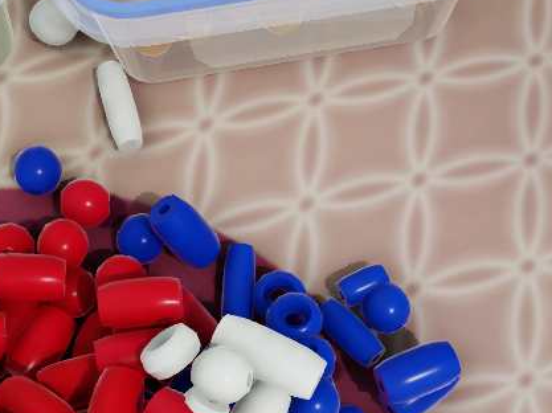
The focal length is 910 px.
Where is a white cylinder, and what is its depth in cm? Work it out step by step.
Pixel: (126, 109)
Opposite edges: (106, 61), (132, 150)
Apparent size = sqrt((132 - 106)^2 + (150 - 61)^2) = 93 px
True size ≈ 3.3 cm
Distance from the camera = focal length * true size / apparent size = 910 * 3.3 / 93 = 32.3 cm
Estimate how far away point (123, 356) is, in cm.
25.7
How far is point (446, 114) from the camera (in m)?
0.321
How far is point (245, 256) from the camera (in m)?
0.295
